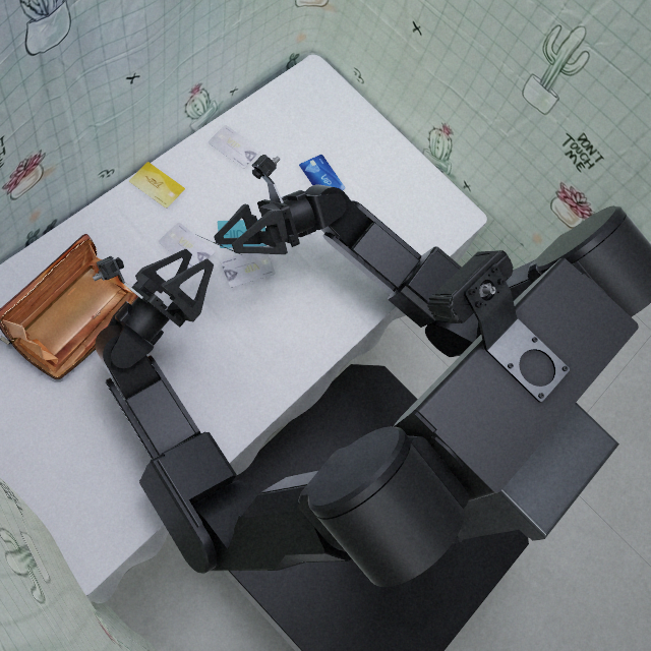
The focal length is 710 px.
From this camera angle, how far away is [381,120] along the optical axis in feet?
4.661

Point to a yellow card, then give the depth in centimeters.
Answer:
(156, 178), 127.8 centimeters

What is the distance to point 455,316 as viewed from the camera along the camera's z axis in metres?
0.687

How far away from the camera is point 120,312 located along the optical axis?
3.374 feet

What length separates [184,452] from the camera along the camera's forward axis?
0.987 metres

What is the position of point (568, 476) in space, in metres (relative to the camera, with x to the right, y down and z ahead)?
(0.281, 0.175, 0.819)

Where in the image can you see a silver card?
(223,137)

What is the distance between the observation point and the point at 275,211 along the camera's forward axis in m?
1.046

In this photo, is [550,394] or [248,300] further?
[248,300]

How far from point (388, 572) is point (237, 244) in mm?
553

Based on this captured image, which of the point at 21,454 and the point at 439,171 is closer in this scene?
the point at 21,454

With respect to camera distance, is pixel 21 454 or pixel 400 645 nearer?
pixel 21 454

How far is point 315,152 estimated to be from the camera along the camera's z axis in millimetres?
1365

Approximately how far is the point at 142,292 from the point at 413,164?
63.5 centimetres

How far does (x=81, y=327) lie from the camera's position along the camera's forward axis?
113.3cm

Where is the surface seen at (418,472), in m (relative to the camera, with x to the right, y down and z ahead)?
(0.088, 0.140, 0.670)

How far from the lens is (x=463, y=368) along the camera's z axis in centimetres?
71.3

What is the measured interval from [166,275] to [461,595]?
99.8 cm

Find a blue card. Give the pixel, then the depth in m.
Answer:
(318, 176), 1.344 m

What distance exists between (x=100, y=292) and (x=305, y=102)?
56.4cm
